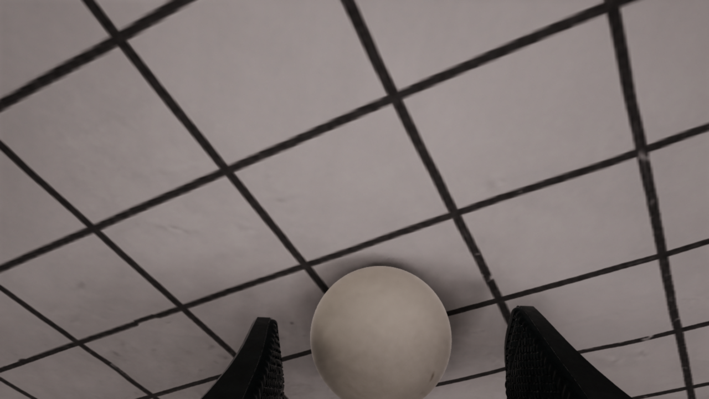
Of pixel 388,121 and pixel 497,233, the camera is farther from pixel 497,233.
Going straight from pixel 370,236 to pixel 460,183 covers 3.0cm.
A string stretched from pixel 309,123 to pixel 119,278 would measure 8.6cm.
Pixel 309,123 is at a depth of 12.5cm.
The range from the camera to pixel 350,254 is 15.3cm.
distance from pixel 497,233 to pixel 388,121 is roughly 4.8cm
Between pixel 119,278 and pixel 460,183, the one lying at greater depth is pixel 119,278.
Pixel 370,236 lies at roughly 14.8cm from the camera.
